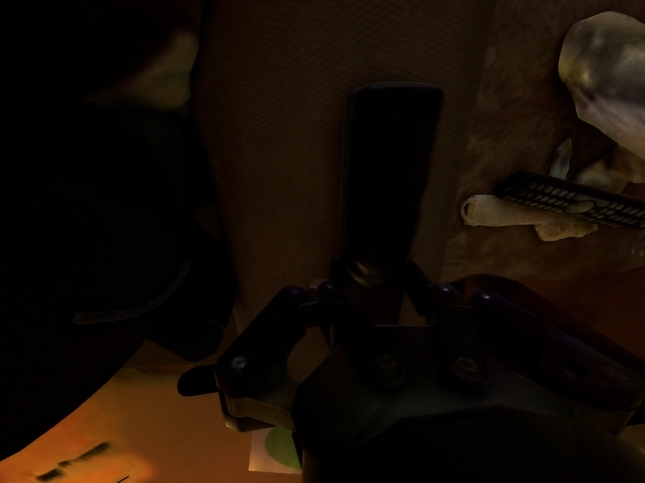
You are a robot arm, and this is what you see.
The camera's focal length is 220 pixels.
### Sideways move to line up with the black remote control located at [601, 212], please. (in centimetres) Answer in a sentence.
The left/right displacement of the black remote control located at [601, 212] relative to the tool tip is 32.2 cm right.

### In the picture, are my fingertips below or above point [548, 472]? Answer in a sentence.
In the picture, the fingertips are above point [548, 472].

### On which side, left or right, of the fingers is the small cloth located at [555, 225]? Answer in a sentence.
Horizontally, the small cloth located at [555, 225] is offset from the gripper to the right.

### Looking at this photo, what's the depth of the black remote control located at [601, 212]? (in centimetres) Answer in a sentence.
The estimated depth of the black remote control located at [601, 212] from the camera is 29.2 cm.

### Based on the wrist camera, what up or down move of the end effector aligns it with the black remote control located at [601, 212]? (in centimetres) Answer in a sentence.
In tool coordinates, the vertical delta from the gripper's pointing axis to the black remote control located at [601, 212] is 2.0 cm up.

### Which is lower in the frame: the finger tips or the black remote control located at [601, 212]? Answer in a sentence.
The finger tips are lower in the frame.

